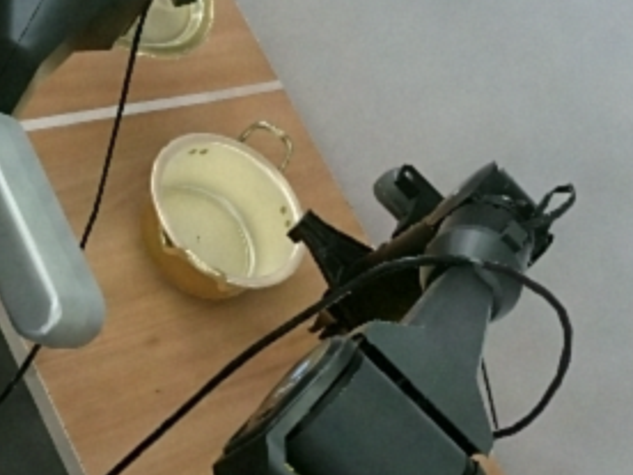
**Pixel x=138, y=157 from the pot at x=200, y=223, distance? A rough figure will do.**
9 cm.

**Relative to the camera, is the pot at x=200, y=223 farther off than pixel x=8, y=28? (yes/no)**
Yes.

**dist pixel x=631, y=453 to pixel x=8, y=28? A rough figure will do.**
72 cm.

